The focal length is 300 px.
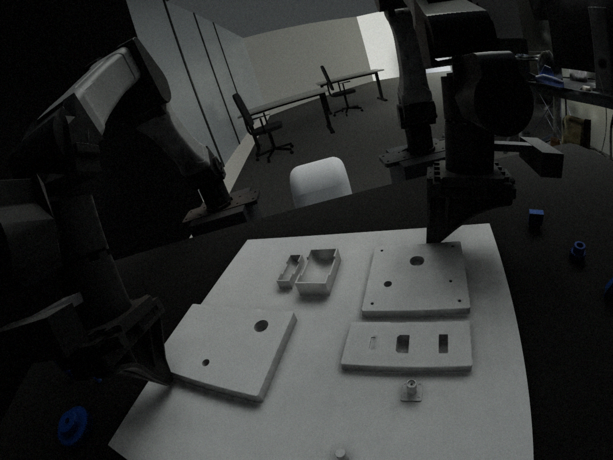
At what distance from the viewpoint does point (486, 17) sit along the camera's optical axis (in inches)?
8.16

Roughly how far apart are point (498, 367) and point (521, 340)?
43mm

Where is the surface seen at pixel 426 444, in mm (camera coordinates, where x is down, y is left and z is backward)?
(158, -88, -173)

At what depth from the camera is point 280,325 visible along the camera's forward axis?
1.010 ft

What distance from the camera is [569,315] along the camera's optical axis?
21.4cm

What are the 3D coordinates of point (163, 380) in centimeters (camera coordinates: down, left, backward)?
(15.4, 14.6, -26.1)

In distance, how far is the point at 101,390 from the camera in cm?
29.7

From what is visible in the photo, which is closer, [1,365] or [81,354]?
[1,365]

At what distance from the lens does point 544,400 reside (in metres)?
0.165

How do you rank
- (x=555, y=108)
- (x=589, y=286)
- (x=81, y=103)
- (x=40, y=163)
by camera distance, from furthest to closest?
1. (x=555, y=108)
2. (x=589, y=286)
3. (x=81, y=103)
4. (x=40, y=163)

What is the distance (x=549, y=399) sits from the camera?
0.163 meters

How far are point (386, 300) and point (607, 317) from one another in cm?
24.7

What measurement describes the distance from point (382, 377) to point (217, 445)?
159 mm

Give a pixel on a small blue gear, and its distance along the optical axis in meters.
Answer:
[578,253], 0.253 meters

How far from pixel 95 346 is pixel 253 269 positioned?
0.906 feet

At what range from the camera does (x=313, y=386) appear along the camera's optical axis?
0.249m

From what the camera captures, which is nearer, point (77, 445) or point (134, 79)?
point (77, 445)

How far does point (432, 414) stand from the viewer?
0.633ft
